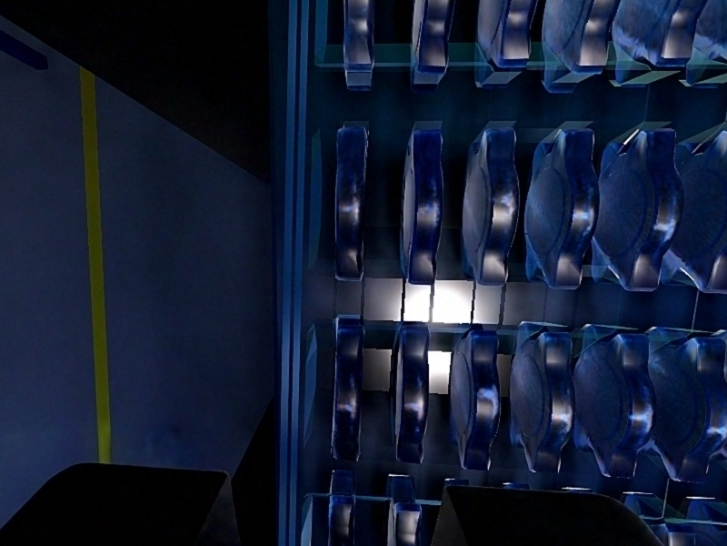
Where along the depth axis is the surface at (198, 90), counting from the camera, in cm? 35.6 centimetres
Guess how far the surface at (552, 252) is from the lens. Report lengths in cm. 12.9 centimetres
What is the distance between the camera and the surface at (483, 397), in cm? 12.4 centimetres
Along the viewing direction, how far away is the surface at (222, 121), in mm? 450 millimetres
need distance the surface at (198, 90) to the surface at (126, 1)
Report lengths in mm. 136 millimetres
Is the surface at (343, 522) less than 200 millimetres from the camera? yes
